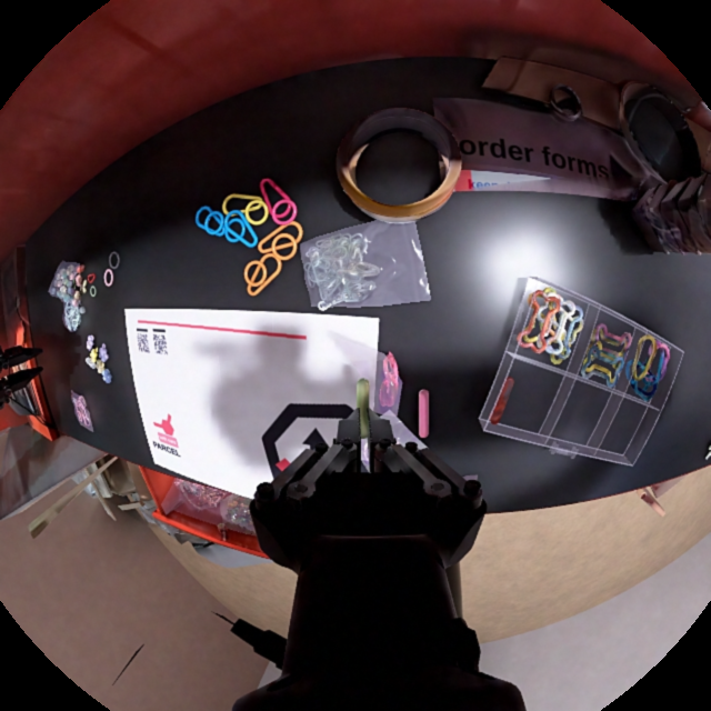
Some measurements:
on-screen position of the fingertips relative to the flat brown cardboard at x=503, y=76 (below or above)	below
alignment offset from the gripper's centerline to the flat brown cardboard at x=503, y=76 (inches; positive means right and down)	(5.0, -11.6)
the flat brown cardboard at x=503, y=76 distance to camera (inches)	6.2
